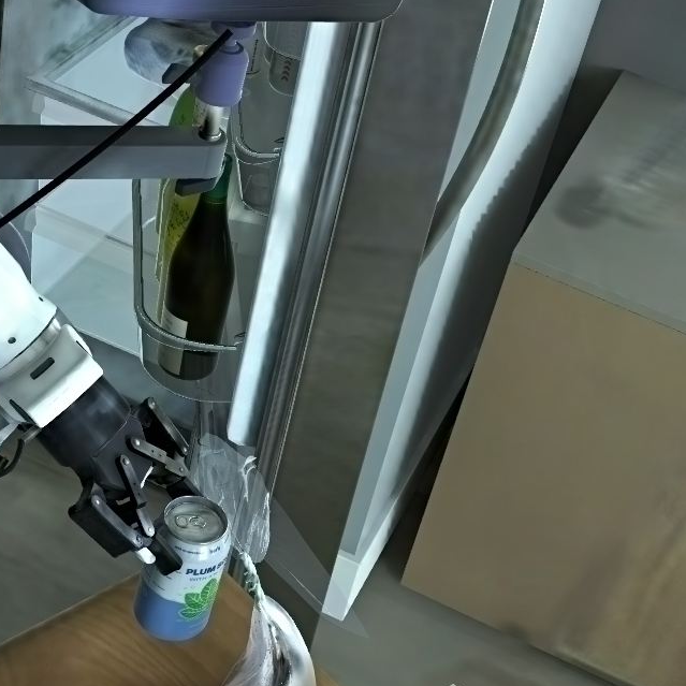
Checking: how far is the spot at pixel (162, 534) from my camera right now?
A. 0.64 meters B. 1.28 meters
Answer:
B.
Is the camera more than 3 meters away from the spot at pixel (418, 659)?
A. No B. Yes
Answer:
A.
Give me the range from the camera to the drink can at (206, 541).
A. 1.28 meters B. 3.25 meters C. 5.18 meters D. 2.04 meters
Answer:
A.
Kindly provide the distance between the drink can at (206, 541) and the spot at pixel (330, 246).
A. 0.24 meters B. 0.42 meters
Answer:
B.
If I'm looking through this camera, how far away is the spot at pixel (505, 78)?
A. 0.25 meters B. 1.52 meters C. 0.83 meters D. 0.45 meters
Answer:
B.
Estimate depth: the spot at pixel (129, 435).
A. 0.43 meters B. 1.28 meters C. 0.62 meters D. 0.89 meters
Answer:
B.
